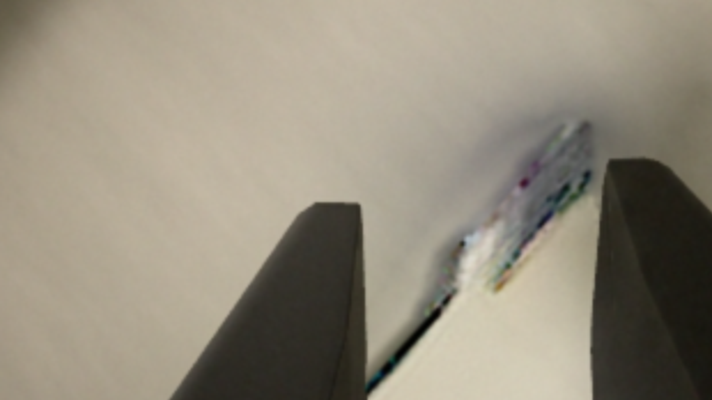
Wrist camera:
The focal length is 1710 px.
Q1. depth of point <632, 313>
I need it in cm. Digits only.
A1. 7.8

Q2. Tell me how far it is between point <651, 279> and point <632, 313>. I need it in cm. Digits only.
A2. 0.5

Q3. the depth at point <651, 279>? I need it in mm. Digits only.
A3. 73

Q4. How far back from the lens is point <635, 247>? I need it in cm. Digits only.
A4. 7.8

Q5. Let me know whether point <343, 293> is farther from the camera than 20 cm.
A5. nope

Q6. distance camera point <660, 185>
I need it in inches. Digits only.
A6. 3.3

